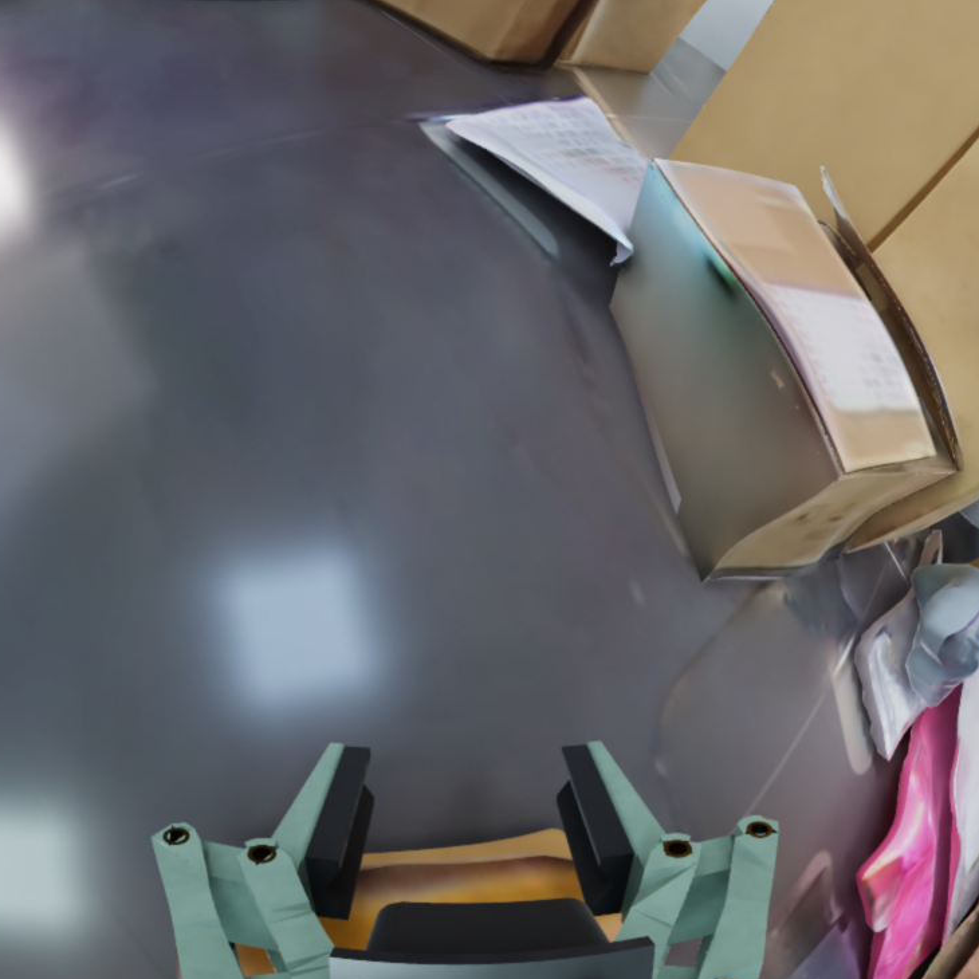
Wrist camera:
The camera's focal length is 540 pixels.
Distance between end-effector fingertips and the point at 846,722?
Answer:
13.3 inches.
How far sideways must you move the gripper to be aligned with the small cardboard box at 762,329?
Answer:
6.2 inches to the right.
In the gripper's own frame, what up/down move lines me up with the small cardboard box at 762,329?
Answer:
6.2 inches up.
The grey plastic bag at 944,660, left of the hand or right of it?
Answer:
Right.
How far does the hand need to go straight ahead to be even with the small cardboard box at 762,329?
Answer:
4.1 inches.
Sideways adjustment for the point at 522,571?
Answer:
1.3 inches to the right.
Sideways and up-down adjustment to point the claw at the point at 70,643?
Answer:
7.0 inches to the left, then 0.3 inches up.
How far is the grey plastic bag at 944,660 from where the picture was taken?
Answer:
10.0 inches.
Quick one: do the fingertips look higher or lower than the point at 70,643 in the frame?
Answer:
Lower.
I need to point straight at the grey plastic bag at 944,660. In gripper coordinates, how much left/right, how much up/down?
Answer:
13.8 inches to the right, then 2.2 inches down.
